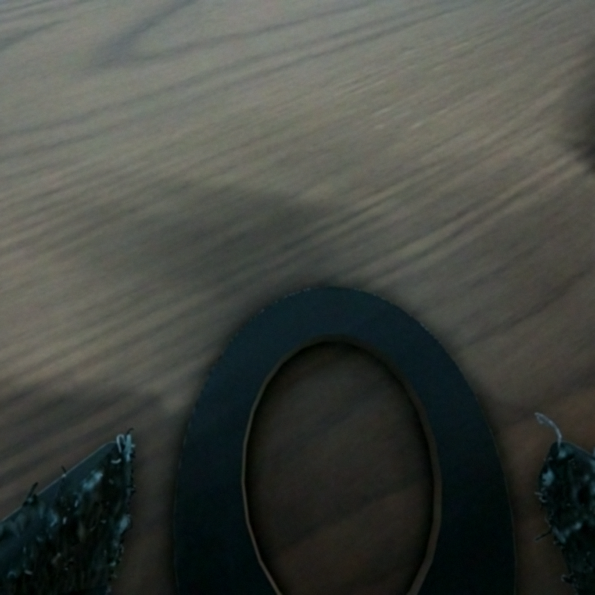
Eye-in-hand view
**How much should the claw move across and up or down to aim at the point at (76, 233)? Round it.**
left by 3 inches; up by 1 inch

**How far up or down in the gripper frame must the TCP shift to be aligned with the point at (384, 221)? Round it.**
up by 1 inch

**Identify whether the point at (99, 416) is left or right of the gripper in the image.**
left

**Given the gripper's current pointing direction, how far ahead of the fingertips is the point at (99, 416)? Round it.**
1 inch

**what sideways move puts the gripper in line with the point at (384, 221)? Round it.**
right by 1 inch

